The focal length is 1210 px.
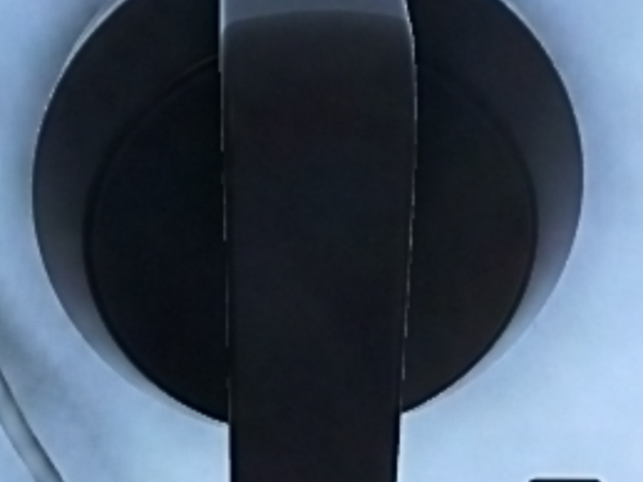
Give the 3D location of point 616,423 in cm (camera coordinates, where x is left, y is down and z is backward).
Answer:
(-4.9, 3.0, -20.2)

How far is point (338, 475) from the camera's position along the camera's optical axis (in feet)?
0.442

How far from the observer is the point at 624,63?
0.173 m

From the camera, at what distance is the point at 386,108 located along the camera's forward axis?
0.391 feet

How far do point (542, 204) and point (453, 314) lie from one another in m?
0.019

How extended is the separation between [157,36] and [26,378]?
0.236 ft

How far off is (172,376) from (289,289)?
0.046 m

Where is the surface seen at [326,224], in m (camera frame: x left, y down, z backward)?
(0.000, -0.002, -0.121)

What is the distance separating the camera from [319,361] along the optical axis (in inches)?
5.03

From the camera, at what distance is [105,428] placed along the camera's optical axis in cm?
20.0

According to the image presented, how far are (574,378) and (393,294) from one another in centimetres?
8.2

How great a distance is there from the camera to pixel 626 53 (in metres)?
0.172

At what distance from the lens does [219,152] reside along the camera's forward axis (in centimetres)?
14.9

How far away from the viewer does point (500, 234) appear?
156mm

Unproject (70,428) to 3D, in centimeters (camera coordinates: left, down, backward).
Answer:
(4.2, 3.1, -19.9)

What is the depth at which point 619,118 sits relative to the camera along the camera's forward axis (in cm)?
17.7
